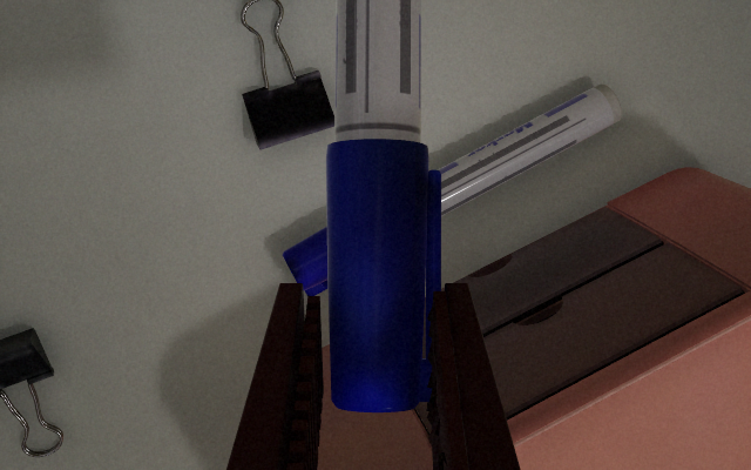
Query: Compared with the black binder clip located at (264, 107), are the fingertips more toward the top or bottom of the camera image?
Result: Bottom.
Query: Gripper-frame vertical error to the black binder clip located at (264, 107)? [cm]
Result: Down by 1.1 centimeters.
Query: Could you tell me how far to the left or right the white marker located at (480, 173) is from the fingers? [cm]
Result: Right by 3.5 centimeters.
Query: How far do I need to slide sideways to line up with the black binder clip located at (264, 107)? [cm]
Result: Left by 3.5 centimeters.
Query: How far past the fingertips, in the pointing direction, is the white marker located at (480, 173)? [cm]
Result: 14.0 centimeters.
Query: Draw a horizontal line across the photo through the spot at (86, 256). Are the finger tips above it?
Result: No.
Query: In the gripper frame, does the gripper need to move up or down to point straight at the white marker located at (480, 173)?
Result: Down.
